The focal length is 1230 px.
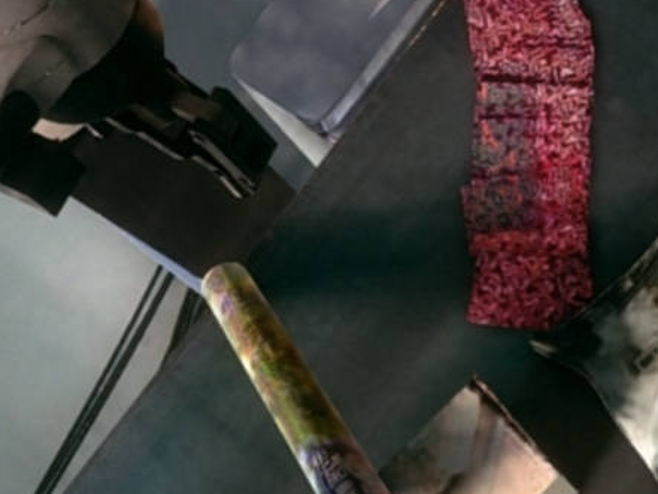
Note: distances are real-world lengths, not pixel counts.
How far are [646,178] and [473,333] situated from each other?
17.8cm

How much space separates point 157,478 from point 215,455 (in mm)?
48

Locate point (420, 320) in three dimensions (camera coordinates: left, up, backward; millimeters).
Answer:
(-70, -56, -942)

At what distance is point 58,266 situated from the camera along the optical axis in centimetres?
189.8

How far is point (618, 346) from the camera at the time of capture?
857 mm

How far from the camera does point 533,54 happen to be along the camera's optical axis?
0.97 metres

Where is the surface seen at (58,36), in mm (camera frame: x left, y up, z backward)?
(105, 83, -501)

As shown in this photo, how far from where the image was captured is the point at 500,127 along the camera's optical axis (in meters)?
0.96

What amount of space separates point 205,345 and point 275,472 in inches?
4.62

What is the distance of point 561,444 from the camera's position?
34.78 inches

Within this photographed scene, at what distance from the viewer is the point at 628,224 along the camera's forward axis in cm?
91.3

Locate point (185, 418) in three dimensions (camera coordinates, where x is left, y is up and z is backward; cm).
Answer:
(10.8, -13.2, -97.6)

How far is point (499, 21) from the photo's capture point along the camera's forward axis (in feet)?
3.24

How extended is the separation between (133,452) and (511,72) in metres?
0.42

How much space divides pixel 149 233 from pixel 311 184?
10.86 inches

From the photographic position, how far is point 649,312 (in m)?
0.85

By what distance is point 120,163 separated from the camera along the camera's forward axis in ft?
3.69
